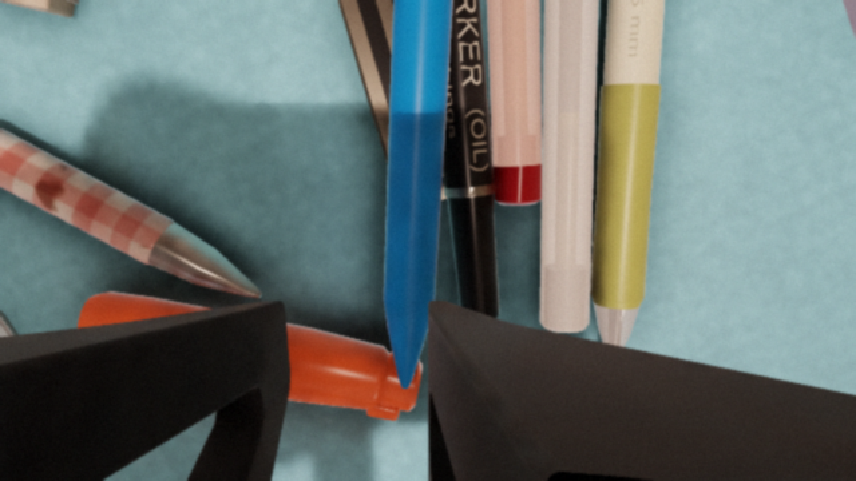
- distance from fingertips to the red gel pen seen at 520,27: 6.7 cm
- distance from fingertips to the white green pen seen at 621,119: 6.7 cm
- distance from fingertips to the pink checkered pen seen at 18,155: 8.3 cm
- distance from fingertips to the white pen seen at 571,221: 5.3 cm
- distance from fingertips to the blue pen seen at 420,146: 3.9 cm
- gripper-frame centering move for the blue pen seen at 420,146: 0.9 cm right; 2.4 cm up
